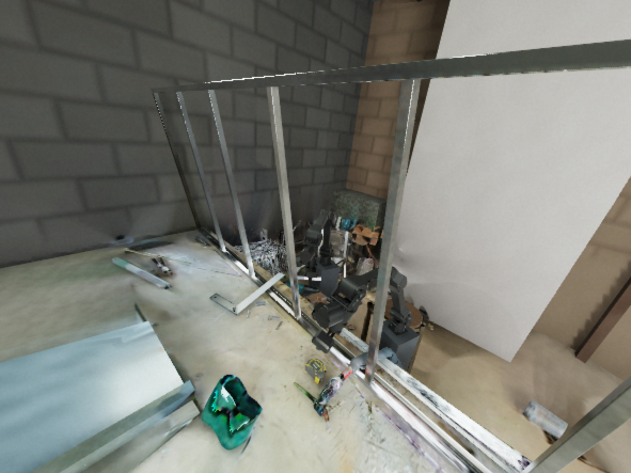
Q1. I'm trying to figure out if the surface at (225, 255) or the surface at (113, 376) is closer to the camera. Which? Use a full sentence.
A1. In this photo, of the surface at (225, 255) and the surface at (113, 376), the one closer to the camera is the surface at (113, 376).

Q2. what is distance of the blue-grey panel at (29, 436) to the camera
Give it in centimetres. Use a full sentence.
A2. The depth of the blue-grey panel at (29, 436) is 62.2 cm.

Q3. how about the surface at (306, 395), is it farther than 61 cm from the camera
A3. yes

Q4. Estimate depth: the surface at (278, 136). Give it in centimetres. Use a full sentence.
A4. From the lens, the surface at (278, 136) is about 70.2 cm away.

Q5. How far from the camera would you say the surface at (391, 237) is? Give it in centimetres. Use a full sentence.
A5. From where the picture was taken, the surface at (391, 237) is about 53.1 cm away.

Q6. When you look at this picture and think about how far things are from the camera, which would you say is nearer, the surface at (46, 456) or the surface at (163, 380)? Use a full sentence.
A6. Comparing the surface at (46, 456) and the surface at (163, 380), the smaller distance from the camera belongs to the surface at (46, 456).

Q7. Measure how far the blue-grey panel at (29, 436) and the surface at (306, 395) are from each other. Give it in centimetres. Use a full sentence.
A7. Measured in 3D, the distance from the blue-grey panel at (29, 436) to the surface at (306, 395) is 71.1 cm.

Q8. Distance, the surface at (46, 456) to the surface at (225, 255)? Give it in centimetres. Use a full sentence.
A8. The distance separating the surface at (46, 456) and the surface at (225, 255) is roughly 105.5 cm.

